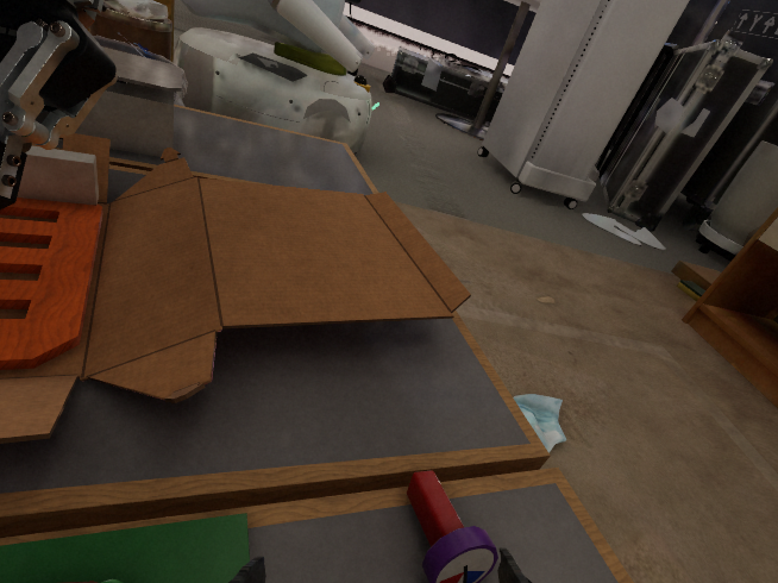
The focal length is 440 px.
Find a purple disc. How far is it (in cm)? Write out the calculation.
Location: (450, 559)
Endpoints: (427, 577), (493, 544)
Span in the image = sqrt((493 - 427)^2 + (577 - 544)^2) = 74 px
Actual span: about 3.7 cm
Distance = focal length * actual span / span in the image = 440 * 3.7 / 74 = 22.0 cm
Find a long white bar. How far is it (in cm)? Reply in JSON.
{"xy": [46, 181], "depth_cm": 37.2}
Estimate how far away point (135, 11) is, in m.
1.213
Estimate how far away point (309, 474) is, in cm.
26.2
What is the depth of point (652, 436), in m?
0.806
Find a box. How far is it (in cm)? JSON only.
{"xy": [261, 262], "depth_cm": 34.9}
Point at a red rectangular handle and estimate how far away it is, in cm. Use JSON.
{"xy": [422, 496], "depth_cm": 25.0}
